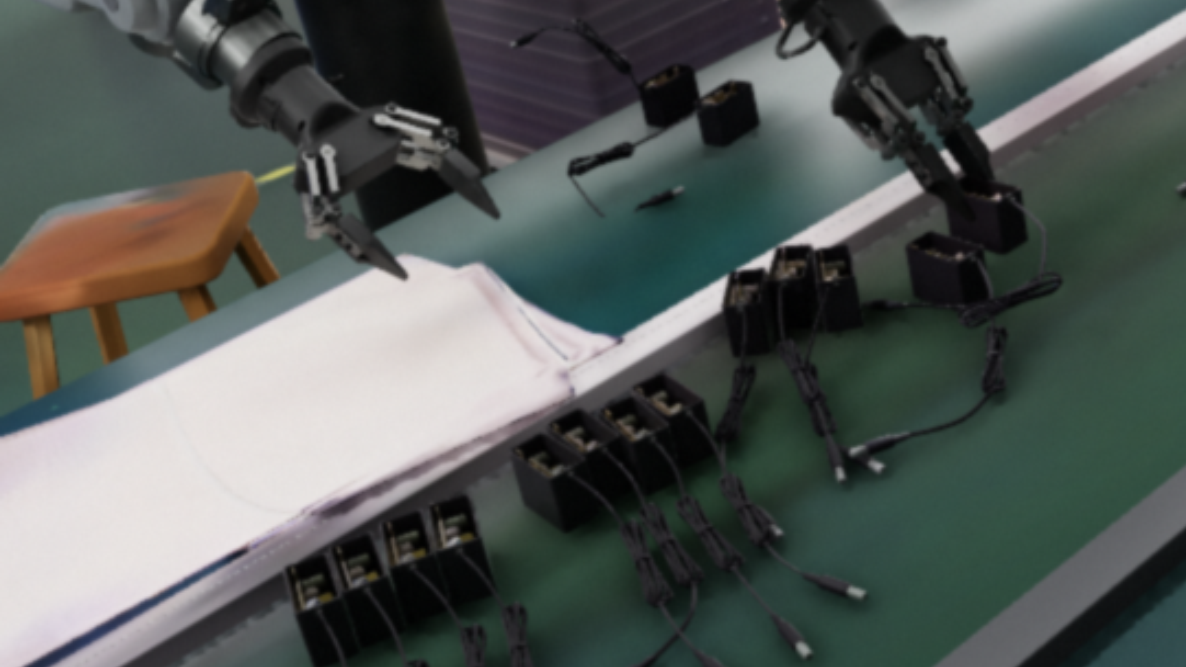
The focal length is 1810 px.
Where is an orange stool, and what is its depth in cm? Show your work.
Location: (93, 251)
Opposite edges: (7, 322), (258, 198)
Apparent size = sqrt((258 - 7)^2 + (322 - 198)^2) = 280 px
Real size ≈ 36.9 cm
Depth = focal length * real size / apparent size = 1810 * 36.9 / 280 = 238.5 cm
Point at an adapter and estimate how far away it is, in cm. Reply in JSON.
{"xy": [641, 431], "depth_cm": 106.7}
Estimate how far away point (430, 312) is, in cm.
133.7
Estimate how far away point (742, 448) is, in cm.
110.1
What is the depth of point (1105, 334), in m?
1.14
